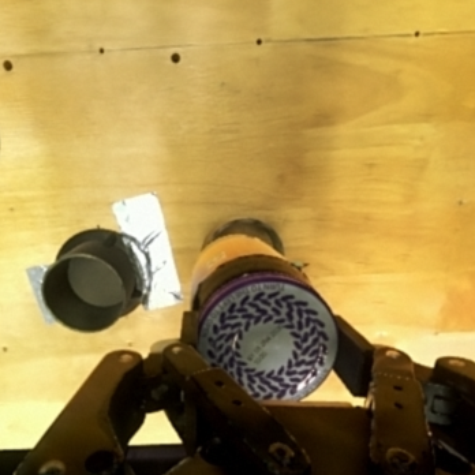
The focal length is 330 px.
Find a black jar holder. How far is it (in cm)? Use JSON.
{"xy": [86, 300], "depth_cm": 37.5}
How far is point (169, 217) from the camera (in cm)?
35.0
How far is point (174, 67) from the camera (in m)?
0.309
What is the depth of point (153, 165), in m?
0.335
